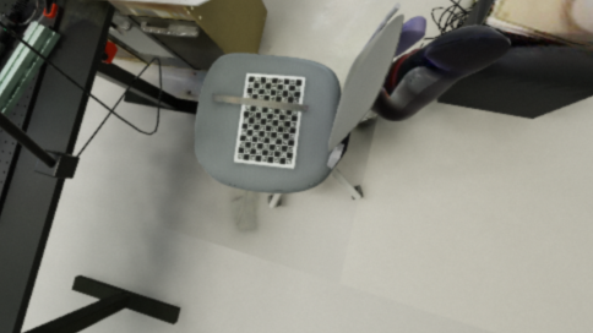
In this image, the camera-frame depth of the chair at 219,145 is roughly 0.90 m.
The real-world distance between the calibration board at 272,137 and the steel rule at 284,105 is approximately 0.11 m.
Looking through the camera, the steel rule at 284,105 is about 0.86 m away.
